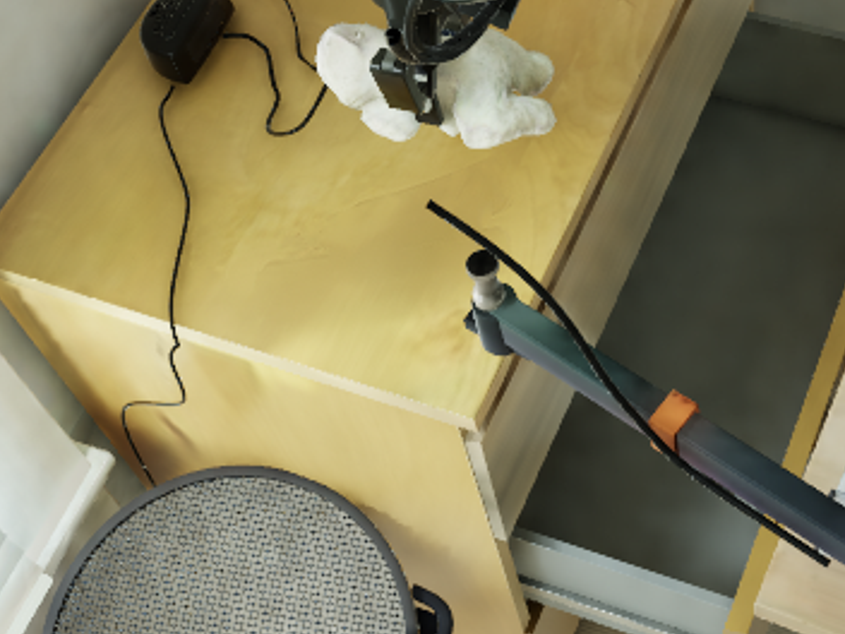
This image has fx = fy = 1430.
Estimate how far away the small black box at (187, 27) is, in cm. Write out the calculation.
Actual size ≈ 6.7 cm
Edge pixels: (153, 4), (215, 46)
Apparent size = √((215 − 153)² + (46 − 4)²) = 75 px
Distance = focal length × actual size / apparent size = 1430 × 6.7 / 75 = 127.7 cm
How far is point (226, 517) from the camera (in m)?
1.41
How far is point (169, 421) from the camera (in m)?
1.43
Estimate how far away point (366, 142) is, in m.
1.30
